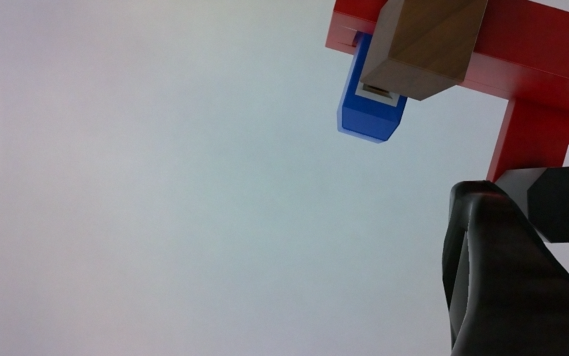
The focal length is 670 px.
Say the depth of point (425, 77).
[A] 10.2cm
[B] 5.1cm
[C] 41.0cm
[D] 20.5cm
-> A
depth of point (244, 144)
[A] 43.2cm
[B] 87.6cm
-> A
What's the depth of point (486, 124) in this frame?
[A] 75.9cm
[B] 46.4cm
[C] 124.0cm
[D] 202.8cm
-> B
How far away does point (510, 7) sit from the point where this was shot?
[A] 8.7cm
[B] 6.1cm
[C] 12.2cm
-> C
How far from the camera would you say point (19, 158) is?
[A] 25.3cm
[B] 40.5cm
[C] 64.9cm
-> B
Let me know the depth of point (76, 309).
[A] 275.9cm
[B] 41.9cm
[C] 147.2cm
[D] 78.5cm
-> B
